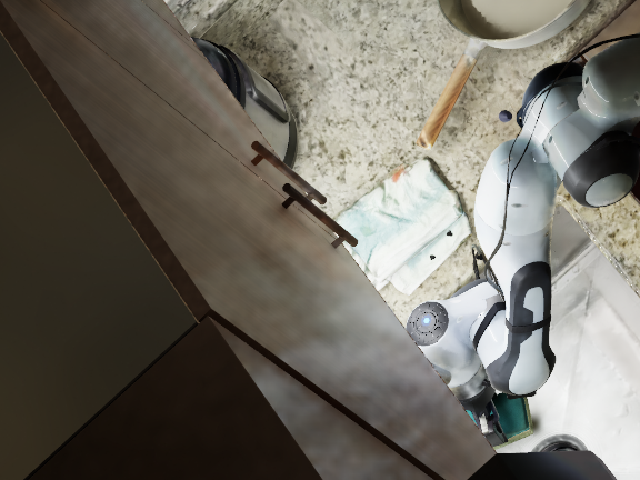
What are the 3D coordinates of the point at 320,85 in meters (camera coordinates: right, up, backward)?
(0.001, 0.250, -5.332)

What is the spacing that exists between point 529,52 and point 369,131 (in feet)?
0.95

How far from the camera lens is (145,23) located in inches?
174.49

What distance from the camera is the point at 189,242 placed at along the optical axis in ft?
11.43

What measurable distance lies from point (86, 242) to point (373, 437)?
1.292 ft

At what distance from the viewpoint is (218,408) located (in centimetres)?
325.6

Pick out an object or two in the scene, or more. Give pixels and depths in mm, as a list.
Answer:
- frying pan [542, 16]: 5157 mm
- cabinet door [230, 220]: 3810 mm

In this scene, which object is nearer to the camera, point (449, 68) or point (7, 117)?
point (7, 117)

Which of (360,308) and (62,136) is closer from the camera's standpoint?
(62,136)

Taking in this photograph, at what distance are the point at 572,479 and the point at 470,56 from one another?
1516 millimetres

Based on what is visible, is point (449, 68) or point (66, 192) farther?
point (449, 68)

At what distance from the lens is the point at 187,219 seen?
11.739 feet

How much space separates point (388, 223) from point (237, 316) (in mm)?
1742

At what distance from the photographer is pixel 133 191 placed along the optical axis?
3.44 metres

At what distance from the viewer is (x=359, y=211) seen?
516.2cm

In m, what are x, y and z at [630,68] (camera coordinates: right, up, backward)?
(0.414, 0.229, -4.410)

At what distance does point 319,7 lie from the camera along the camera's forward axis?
17.714ft

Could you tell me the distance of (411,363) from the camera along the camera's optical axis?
414.0cm
